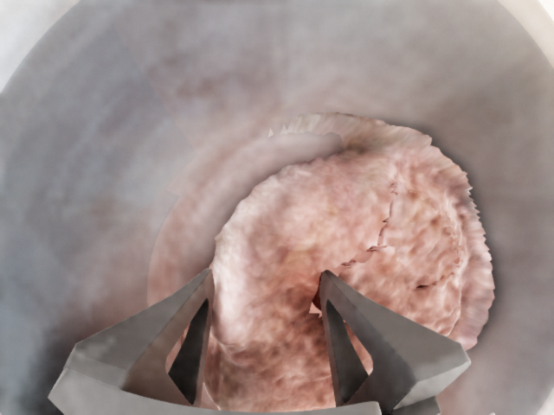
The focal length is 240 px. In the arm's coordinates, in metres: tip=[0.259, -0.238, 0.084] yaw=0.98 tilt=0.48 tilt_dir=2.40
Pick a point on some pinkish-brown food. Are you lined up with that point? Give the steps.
Pinkish-brown food: at (363, 146)
Spot straight below the gripper: (264, 270)
Error right in the picture ≈ 0.054 m
Error up in the picture ≈ 0.071 m
Picture right, in the arm's axes = (cos(yaw), sin(yaw)) = (cos(0.98), sin(0.98)) = (0.557, 0.830)
Picture up, in the arm's axes = (-sin(yaw), cos(yaw)) = (-0.830, 0.557)
Move = error right × picture right + error up × picture up = 0.054 × (0.557, 0.830) + 0.071 × (-0.830, 0.557) = (-0.029, 0.084) m
New position = tip + move = (0.259, -0.238) + (-0.029, 0.084) = (0.230, -0.154) m
Length of the move = √((-0.029)² + 0.084²) = 0.089 m
Lined up (within 0.02 m)? 0.089 ≥ 0.02, so no
